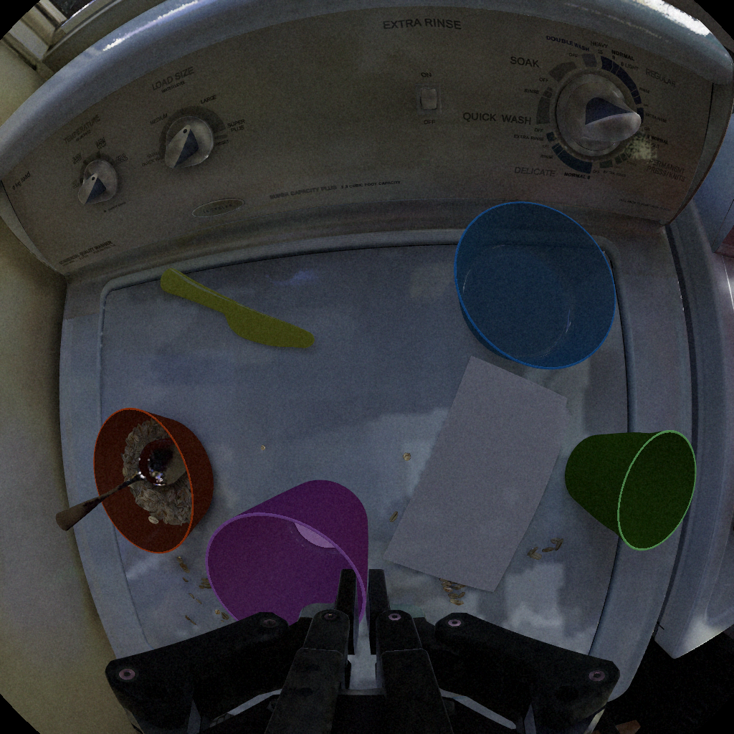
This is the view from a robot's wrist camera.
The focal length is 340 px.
**Between the metal spoon seen at (153, 459) and the green cup seen at (609, 472), which is at greater depth? Answer in JSON.**
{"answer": "metal spoon"}

**does the camera sit more than 30 centimeters from the bowl seen at (525, 291)
Answer in JSON.**
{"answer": false}

**Tell me how far into the scene the spot at (644, 162) sits, measured from the camera. Answer in centimetres. Answer in JSON.**
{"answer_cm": 16.5}

